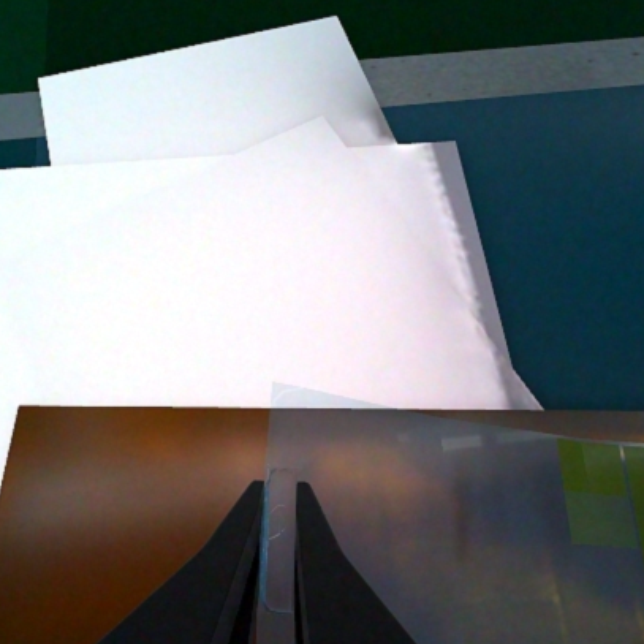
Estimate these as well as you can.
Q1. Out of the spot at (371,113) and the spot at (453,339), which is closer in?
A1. spot at (453,339)

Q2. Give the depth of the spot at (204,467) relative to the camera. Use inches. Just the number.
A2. 7.3

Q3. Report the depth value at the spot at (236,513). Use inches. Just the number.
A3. 3.2

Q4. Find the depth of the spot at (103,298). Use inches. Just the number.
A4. 8.5

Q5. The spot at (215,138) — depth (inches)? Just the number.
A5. 10.5

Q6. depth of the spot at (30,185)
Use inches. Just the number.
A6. 9.5

